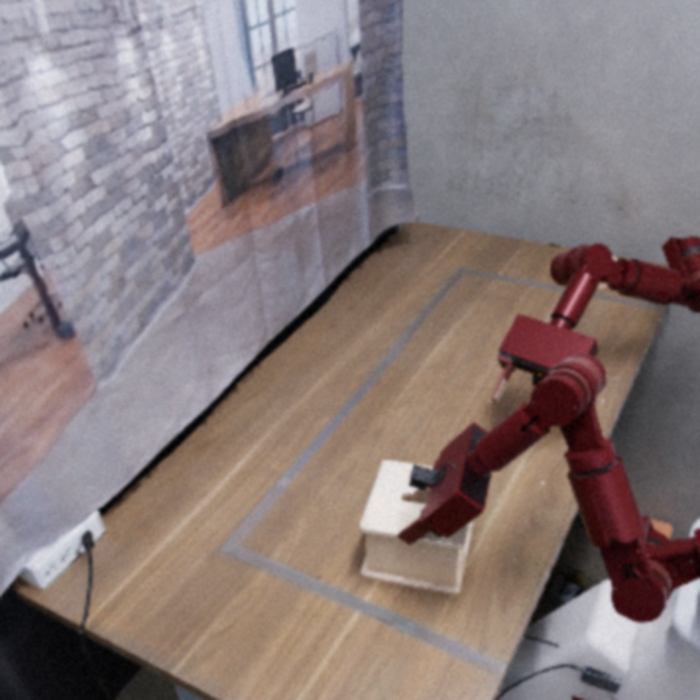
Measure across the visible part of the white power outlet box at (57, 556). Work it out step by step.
Real size ≈ 14.4 cm
Edges: (29, 581), (101, 518)
Size in pixels = √((101 − 29)² + (581 − 518)²) = 96 px
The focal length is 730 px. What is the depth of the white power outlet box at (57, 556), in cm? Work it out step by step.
Distance = focal length × real size / size in pixels = 730 × 14.4 / 96 = 109.5 cm
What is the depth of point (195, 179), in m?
1.174
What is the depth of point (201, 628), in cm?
104.8
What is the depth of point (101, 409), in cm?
111.3
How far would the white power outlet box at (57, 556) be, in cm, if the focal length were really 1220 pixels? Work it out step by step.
Distance = focal length × real size / size in pixels = 1220 × 14.4 / 96 = 183.0 cm
